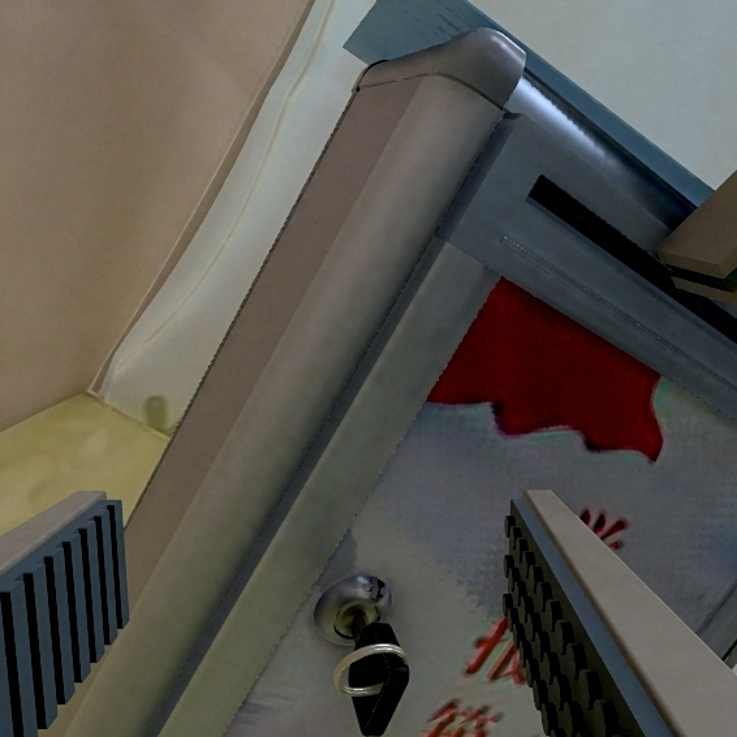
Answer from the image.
Q: how much to move the arm left or right and up or down so it lines up with the black headed key seen at (x=378, y=677)
A: 0.9 centimetres to the right, 5.1 centimetres down
Q: How far must the end effector move forward until its tips are level with the black headed key seen at (x=378, y=677)?
A: about 4.3 centimetres
Q: Is the point at (x=666, y=393) inside 8.5 centimetres of the manipulator's finger tips? Write 1 for yes and 0 for no.
A: 0
Q: Check the distance from my fingertips to the point at (x=261, y=735).
A: about 11.3 centimetres
